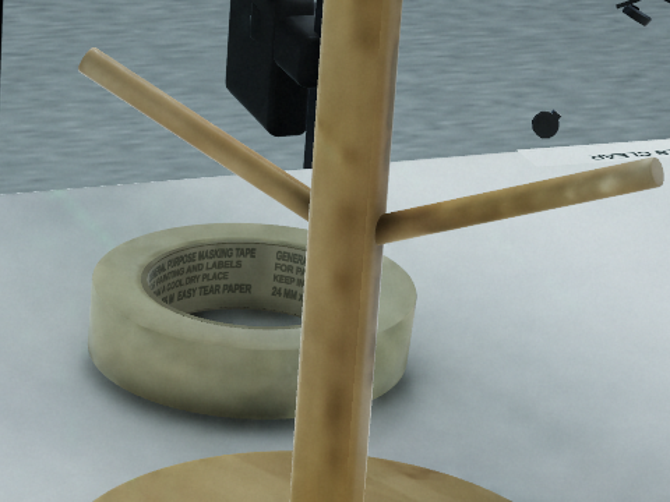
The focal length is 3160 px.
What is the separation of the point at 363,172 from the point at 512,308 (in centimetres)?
30.4

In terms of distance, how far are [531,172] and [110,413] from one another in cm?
30.0

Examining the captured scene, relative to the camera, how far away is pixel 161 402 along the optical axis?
1077 mm

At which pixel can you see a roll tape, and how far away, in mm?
(140, 294), 1096 mm

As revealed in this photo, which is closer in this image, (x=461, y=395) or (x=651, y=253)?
(x=461, y=395)

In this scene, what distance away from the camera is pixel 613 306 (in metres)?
1.184

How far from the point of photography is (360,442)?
918 millimetres

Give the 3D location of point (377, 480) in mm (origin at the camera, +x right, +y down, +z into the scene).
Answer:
(13, 72, 998)

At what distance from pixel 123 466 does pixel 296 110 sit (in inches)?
17.69

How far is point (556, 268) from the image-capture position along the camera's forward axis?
1215 millimetres

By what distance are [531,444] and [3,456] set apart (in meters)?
0.178

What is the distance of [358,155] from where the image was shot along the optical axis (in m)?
0.878

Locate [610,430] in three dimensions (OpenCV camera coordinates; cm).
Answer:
(9.4, 6.1, 108.3)

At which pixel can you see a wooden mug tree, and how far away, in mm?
(352, 280), 893 mm

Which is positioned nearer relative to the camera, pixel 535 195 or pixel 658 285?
pixel 535 195

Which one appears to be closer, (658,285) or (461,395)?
(461,395)

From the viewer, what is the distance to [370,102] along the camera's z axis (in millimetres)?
873

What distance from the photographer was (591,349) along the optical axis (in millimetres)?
1146

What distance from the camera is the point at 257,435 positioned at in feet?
3.483
